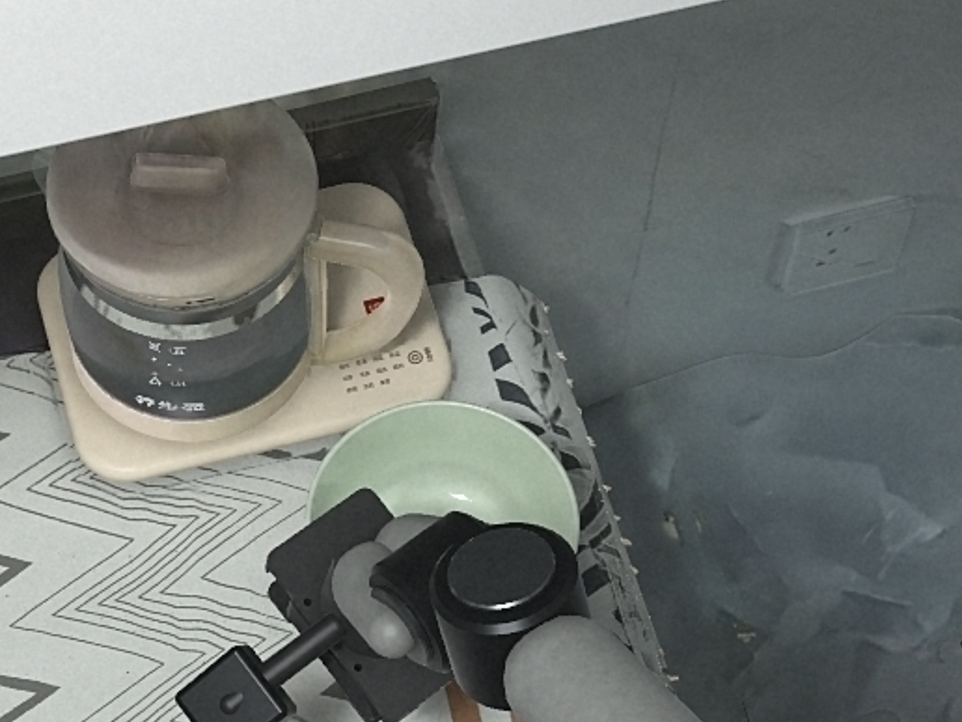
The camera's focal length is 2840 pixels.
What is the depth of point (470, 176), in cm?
181.0
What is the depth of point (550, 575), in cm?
118.6
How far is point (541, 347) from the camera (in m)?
1.681
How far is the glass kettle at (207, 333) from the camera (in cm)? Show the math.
Real size ≈ 19.4 cm
Opposite edges: (72, 352), (417, 304)
Apparent size = √((417 − 72)² + (352 − 304)²) = 348 px
Depth = focal length × real size ÷ apparent size = 2840 × 19.4 ÷ 348 = 158.3 cm
